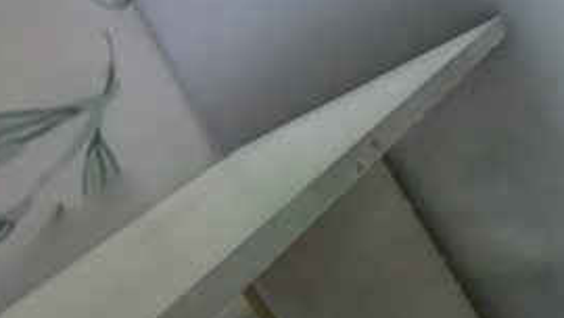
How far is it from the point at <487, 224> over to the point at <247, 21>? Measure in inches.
8.4

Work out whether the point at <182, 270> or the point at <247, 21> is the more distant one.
point at <247, 21>

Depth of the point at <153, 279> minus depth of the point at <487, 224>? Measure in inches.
-7.7

